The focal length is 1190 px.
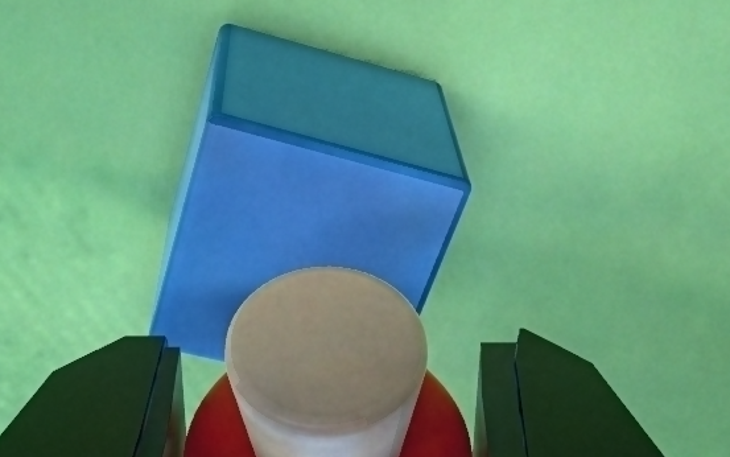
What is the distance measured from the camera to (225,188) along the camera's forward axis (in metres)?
0.12

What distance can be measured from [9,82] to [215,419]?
0.202 ft

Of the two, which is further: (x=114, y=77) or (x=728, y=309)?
(x=728, y=309)

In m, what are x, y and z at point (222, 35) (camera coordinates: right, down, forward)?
(-0.017, -0.023, 0.141)

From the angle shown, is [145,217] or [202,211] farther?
[145,217]

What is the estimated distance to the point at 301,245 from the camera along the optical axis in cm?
12.8

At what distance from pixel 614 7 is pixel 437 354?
55 millimetres

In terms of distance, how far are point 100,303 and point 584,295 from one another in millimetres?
67

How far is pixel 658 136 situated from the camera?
0.16 meters

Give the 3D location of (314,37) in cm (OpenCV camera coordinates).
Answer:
(-0.6, -2.4, 14.7)

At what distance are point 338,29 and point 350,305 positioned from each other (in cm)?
5.8

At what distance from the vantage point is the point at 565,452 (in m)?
0.10

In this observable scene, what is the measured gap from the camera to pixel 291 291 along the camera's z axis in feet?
0.32

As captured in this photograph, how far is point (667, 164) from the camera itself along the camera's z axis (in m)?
0.16

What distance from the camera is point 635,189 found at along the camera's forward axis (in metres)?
0.16

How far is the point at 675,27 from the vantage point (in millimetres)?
149

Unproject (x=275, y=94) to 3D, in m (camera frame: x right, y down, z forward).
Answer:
(-0.010, -0.015, 0.129)

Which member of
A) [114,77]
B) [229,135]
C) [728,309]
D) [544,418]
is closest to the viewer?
[544,418]

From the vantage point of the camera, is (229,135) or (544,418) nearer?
(544,418)

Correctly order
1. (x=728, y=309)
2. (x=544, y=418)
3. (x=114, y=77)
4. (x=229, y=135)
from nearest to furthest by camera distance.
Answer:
(x=544, y=418)
(x=229, y=135)
(x=114, y=77)
(x=728, y=309)

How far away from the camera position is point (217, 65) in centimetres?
13.2

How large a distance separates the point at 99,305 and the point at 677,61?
0.274ft

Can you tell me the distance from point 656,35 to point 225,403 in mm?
75
